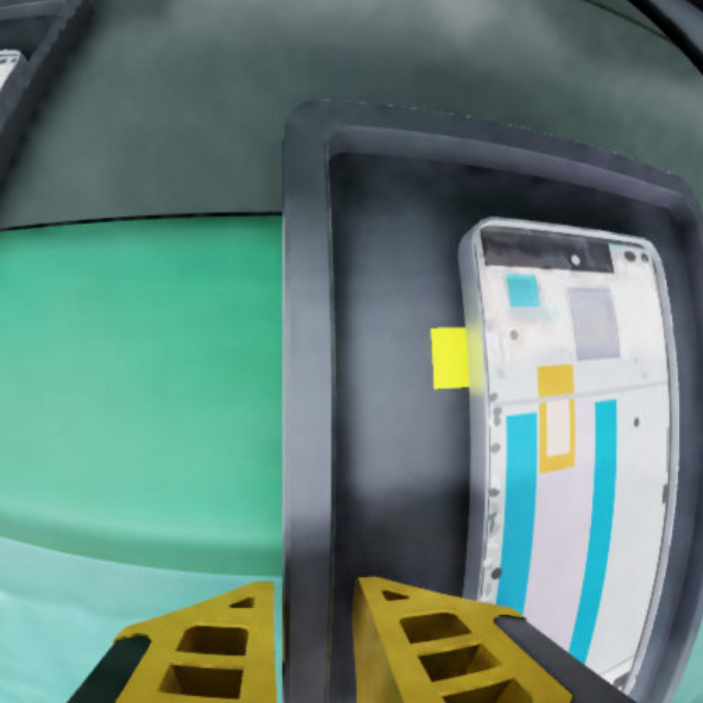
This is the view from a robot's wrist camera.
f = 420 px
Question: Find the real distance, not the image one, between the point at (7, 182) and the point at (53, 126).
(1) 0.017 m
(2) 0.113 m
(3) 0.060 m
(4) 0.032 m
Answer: 4

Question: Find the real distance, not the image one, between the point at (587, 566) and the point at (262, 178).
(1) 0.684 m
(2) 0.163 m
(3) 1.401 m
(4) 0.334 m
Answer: 2

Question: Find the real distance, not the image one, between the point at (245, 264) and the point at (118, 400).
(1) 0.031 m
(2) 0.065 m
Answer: 2

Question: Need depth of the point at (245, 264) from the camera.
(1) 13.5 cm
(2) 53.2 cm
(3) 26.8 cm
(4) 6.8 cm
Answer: 1

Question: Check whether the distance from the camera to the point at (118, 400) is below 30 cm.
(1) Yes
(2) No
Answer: 1

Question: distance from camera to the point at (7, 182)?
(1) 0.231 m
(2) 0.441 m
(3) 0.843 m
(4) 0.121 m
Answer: 4

